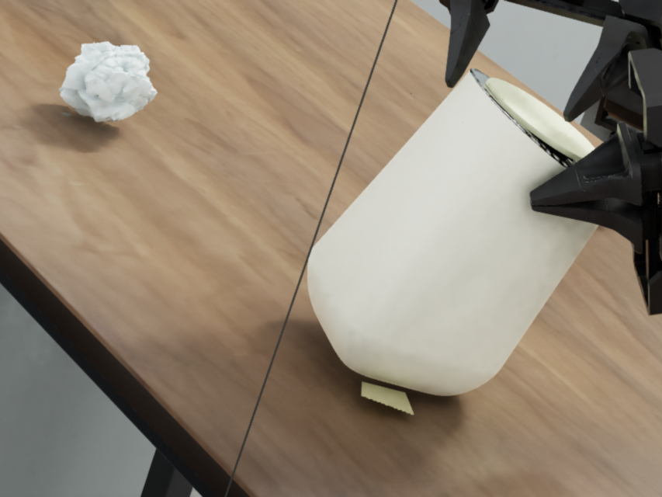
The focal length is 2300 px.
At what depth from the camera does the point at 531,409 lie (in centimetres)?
167.2

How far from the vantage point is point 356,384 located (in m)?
1.62

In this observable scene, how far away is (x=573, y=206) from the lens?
154.0 centimetres

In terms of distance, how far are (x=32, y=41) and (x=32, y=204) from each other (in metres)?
0.31

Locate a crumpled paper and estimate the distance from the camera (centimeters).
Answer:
(92, 92), 182.9 centimeters

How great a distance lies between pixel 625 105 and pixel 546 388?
1.352 feet

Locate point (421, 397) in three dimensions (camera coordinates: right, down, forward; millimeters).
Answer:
(65, 106, 1637)

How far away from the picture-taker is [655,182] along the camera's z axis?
1.52 metres

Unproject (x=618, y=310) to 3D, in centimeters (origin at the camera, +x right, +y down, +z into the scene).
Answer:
(23.3, 5.0, 186.9)

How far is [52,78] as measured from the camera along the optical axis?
192.9 cm

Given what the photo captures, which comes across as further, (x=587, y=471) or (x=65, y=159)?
(x=65, y=159)

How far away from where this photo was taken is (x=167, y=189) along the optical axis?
5.935 ft

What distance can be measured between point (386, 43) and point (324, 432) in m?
0.77

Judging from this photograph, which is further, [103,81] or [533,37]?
[533,37]

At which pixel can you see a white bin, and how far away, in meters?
(430,290), 1.570 meters

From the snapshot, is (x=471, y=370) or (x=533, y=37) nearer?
(x=471, y=370)

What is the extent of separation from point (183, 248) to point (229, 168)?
6.57 inches

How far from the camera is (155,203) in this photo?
1781mm

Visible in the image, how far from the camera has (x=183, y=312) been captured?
164.0cm
